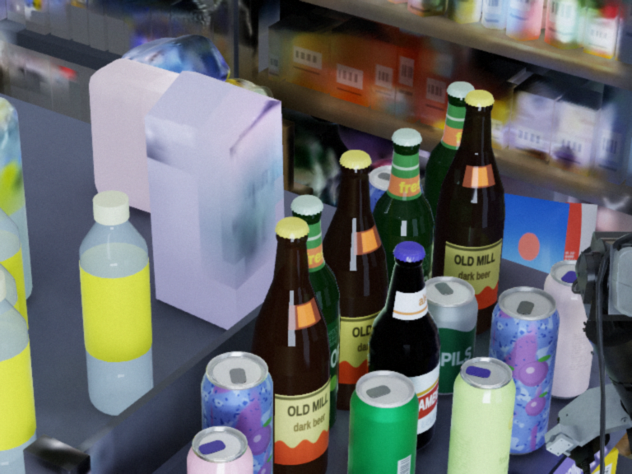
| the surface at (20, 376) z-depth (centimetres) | 148 |
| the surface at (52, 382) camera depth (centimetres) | 173 |
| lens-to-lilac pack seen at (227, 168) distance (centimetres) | 171 |
